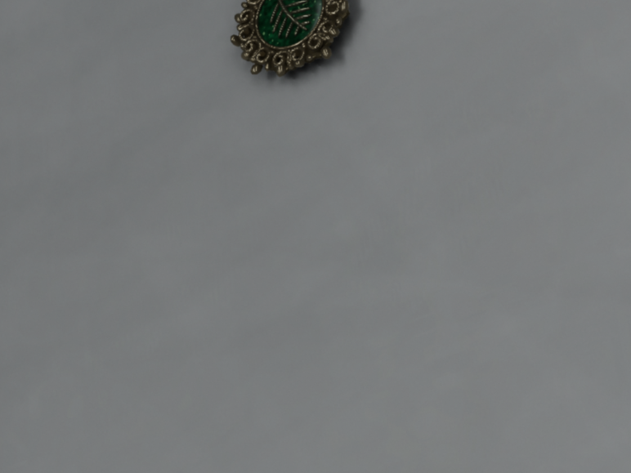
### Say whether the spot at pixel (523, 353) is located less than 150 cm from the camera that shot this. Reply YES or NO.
YES

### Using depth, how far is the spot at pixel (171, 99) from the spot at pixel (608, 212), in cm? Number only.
15.0

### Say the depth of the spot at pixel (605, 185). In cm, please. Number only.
63.1

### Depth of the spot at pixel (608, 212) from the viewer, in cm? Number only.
62.7

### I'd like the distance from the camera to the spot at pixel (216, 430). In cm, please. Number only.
66.3

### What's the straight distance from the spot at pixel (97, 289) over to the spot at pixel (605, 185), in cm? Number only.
15.4

